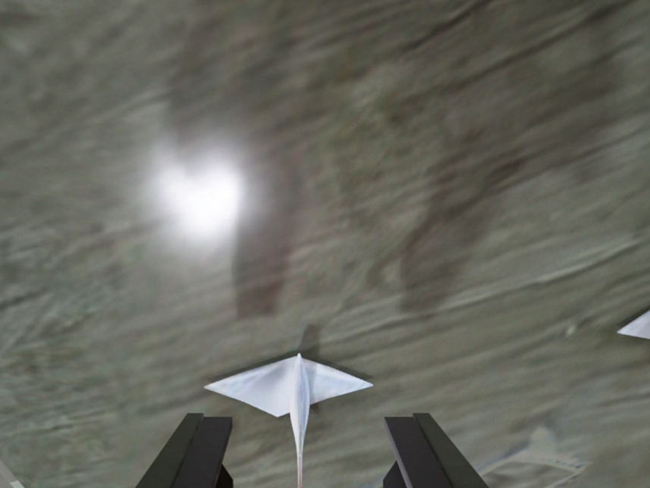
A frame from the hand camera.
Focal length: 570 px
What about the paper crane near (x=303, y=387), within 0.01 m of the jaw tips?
No
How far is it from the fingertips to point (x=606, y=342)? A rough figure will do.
0.12 m
